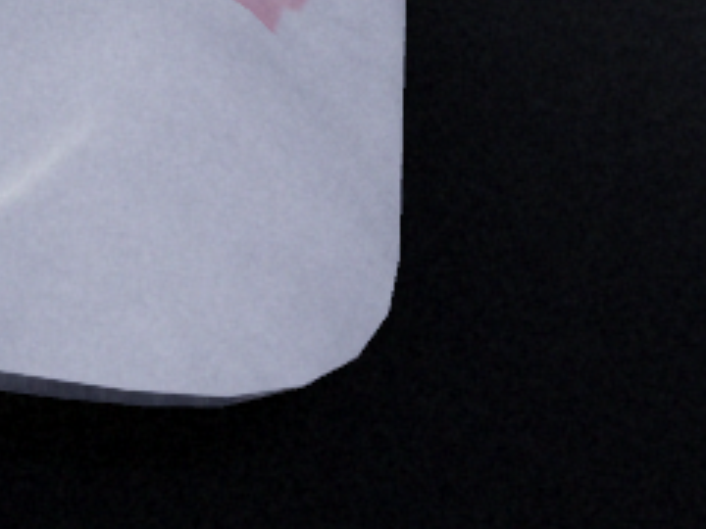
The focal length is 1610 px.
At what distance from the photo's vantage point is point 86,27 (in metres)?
0.133

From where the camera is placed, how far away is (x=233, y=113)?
0.453 ft

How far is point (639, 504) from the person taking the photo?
182 mm

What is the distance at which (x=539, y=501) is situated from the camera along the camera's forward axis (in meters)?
0.176

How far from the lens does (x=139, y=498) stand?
15.5 cm

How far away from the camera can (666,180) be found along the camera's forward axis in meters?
0.231

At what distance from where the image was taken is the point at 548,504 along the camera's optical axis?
0.579ft

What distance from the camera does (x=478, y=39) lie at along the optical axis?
9.43 inches

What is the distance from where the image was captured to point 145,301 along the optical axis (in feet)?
0.432

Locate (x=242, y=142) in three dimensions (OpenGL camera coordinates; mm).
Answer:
(-10, 11, -138)

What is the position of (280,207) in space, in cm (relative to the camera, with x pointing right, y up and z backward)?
(-0.6, 0.5, -14.1)
